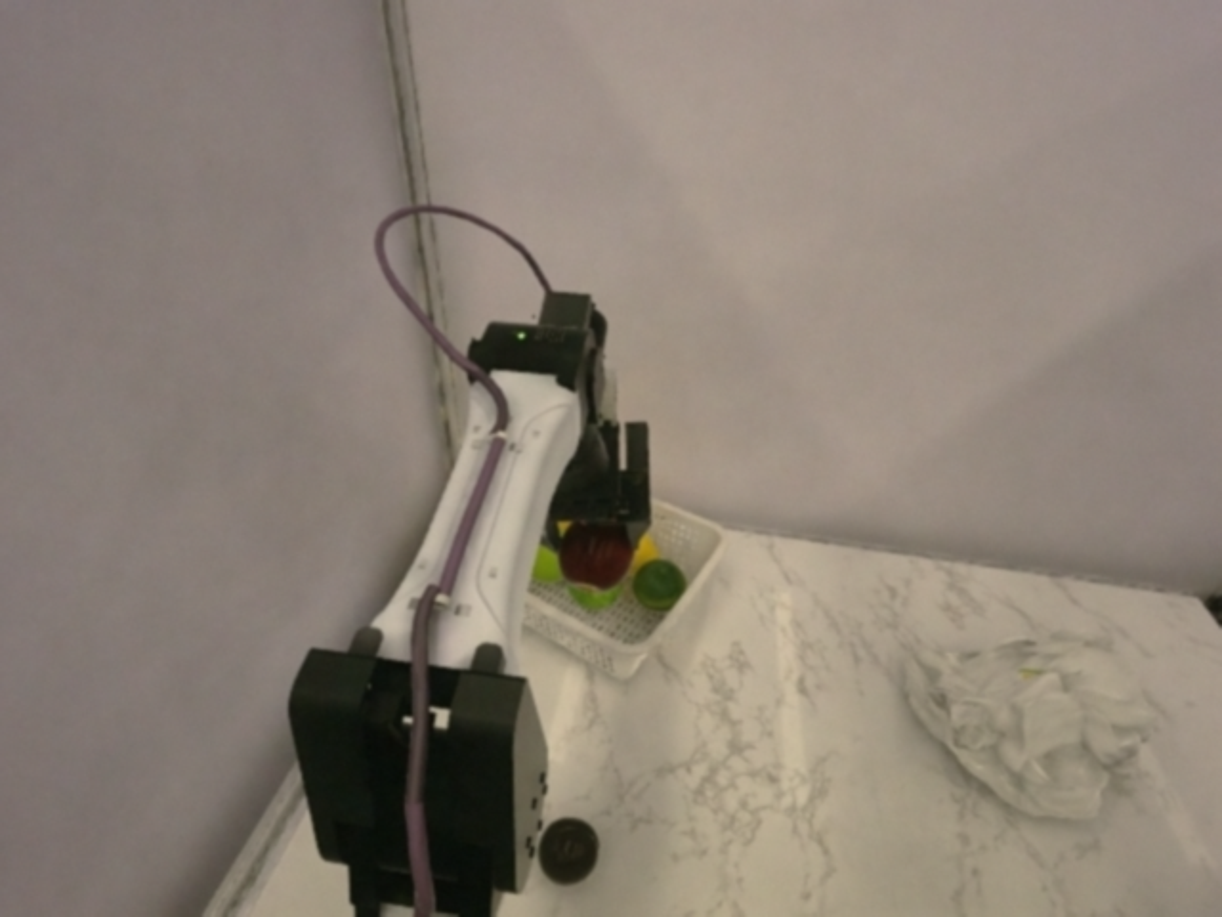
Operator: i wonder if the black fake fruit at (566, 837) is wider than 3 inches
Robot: No.
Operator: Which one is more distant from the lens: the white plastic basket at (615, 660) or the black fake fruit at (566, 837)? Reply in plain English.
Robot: Ranking the white plastic basket at (615, 660) and the black fake fruit at (566, 837) by depth, the farther comes out as the white plastic basket.
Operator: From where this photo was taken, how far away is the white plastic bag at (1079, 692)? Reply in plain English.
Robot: From where the picture was taken, the white plastic bag at (1079, 692) is about 24.7 inches away.
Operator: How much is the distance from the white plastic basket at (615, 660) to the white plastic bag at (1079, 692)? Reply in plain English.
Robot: A straight line from the white plastic basket at (615, 660) to the white plastic bag at (1079, 692) would be 18.9 inches long.
